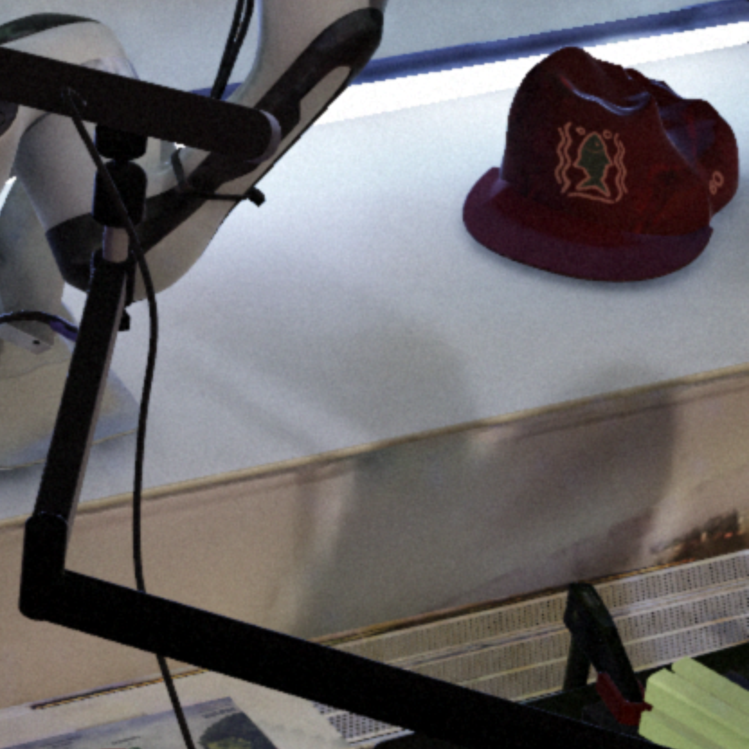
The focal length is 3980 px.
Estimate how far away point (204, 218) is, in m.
2.414
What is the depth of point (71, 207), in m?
2.418
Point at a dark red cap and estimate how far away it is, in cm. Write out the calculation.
Location: (625, 197)
Opposite edges: (506, 132), (712, 230)
Apparent size = √((712 - 506)² + (230 - 132)²) = 228 px
Real size ≈ 17.4 cm
Distance = focal length · real size / apparent size = 3980 · 17.4 / 228 = 303.7 cm
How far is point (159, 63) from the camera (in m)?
3.003
